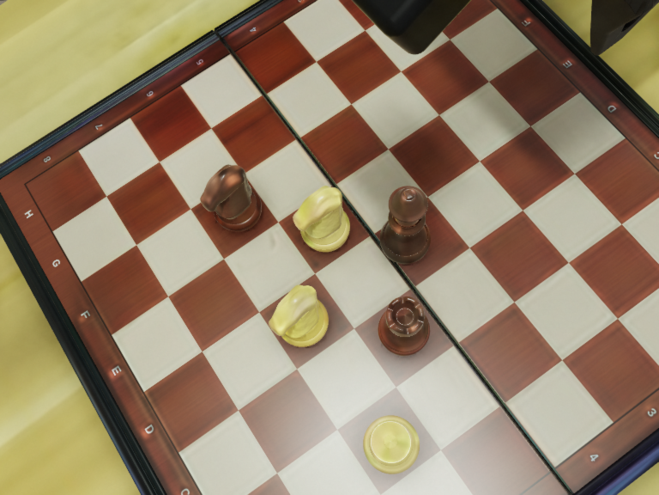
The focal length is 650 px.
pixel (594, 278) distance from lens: 32.1 centimeters
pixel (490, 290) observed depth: 32.3 centimeters
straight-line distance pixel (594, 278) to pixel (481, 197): 6.9 centimeters
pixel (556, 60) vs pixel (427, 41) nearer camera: pixel (427, 41)
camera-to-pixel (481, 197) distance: 34.0 centimeters
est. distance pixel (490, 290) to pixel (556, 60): 13.9 centimeters
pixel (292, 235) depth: 34.2 centimeters
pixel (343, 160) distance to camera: 35.3 centimeters
